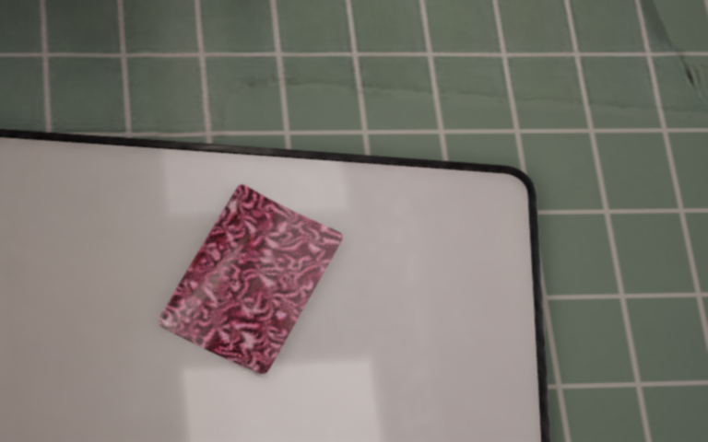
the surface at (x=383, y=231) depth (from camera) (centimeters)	94.2
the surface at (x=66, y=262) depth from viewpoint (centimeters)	90.9
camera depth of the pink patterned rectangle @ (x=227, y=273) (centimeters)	91.8
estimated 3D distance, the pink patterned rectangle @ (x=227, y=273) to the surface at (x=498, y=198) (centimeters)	14.0
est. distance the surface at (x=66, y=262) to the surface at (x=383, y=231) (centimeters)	15.0
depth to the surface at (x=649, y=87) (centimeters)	101.3
